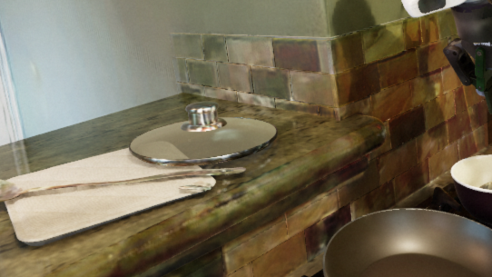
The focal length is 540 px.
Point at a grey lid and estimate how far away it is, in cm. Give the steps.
Pixel: (190, 142)
Edges: (133, 139), (275, 126)
Size in pixels = √((275 - 133)² + (139 - 126)²) = 143 px
Real size ≈ 18.7 cm
Depth = focal length · real size / size in pixels = 540 · 18.7 / 143 = 70.6 cm
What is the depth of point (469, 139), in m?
1.031
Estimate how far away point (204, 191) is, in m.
0.569
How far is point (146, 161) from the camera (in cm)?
65.3
